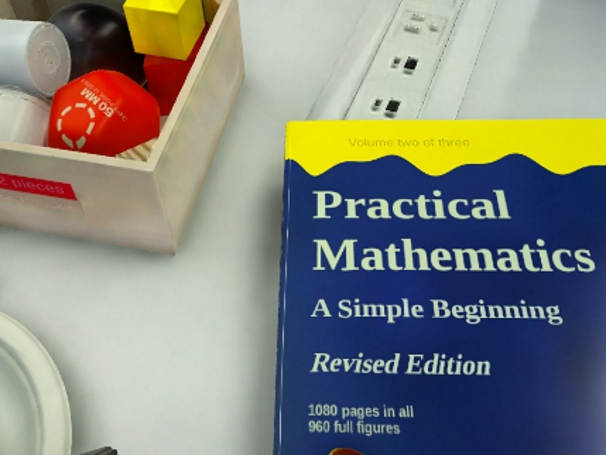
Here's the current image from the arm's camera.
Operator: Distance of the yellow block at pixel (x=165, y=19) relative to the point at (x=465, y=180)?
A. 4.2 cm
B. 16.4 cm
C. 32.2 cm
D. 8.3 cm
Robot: B
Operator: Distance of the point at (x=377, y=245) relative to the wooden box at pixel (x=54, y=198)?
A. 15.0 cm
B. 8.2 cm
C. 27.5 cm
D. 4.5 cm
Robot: A
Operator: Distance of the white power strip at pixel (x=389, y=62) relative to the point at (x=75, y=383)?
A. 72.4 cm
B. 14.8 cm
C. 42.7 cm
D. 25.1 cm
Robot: D
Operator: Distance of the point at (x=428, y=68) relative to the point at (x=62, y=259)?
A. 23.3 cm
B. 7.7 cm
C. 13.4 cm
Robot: A
